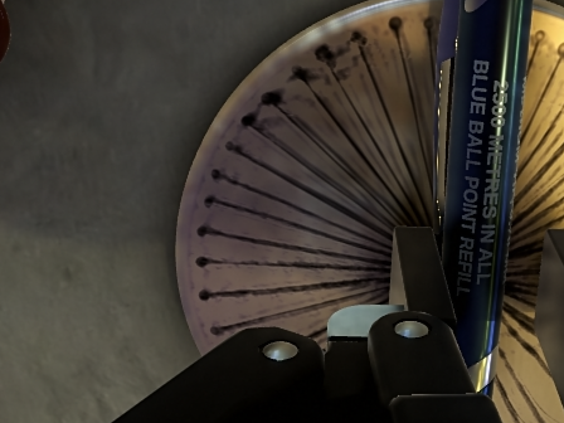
For this image, determine the depth of the surface at (268, 214).
Answer:
0.174 m
What is the depth value of the surface at (320, 317)?
Answer:
0.181 m
Tell me the distance from the camera to the blue pen at pixel (473, 242).
Answer:
0.161 m
The surface at (406, 266) closer than 0.38 m to the lens? (yes/no)
Answer:
Yes
How far into the scene is the surface at (42, 244), counting from the camera?
Answer:
0.187 m
